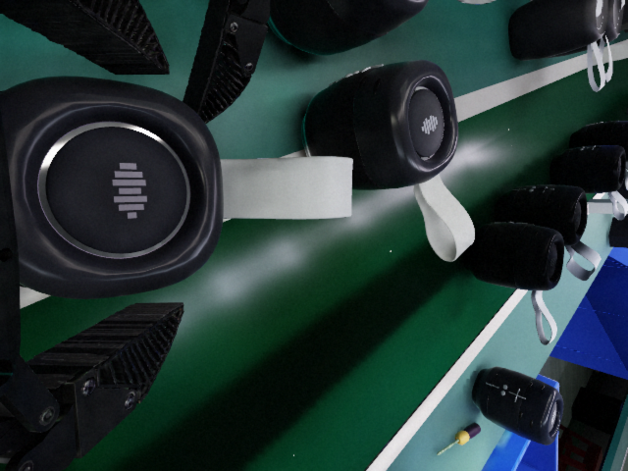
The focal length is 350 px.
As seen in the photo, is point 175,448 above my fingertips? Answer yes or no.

no

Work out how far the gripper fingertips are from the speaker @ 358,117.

7.2 inches

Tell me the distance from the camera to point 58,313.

10.6 inches

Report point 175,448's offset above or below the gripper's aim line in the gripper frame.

9.7 inches down

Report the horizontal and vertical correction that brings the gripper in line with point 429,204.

6.8 inches to the right; 0.4 inches down

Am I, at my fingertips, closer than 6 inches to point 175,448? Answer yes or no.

no

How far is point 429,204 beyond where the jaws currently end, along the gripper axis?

6.6 inches

